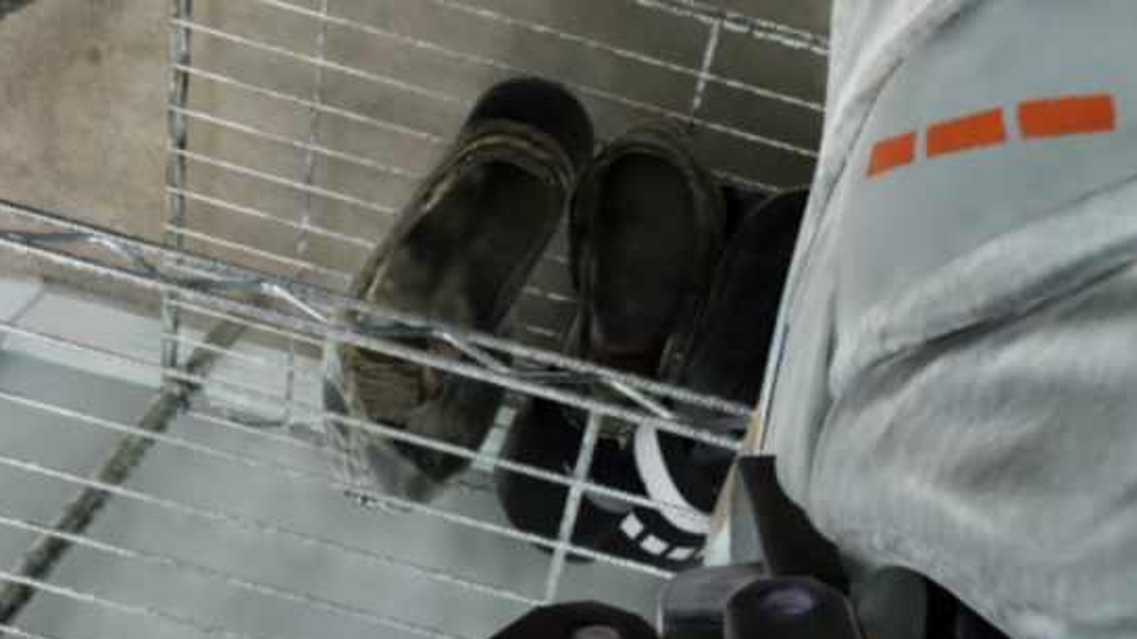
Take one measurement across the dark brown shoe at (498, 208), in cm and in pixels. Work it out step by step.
Actual size ≈ 8.8 cm
Endpoints: (427, 178), (555, 233)
Size in the image = √((555 - 427)² + (233 - 178)²) = 139 px
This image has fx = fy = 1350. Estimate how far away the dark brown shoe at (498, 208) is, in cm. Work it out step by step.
Depth = focal length · actual size / size in the image = 1350 · 8.8 / 139 = 85.5 cm
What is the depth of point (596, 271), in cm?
90.4
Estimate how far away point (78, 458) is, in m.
1.03
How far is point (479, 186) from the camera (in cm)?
86.3
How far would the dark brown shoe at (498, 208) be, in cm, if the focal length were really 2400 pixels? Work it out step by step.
Depth = focal length · actual size / size in the image = 2400 · 8.8 / 139 = 151.9 cm
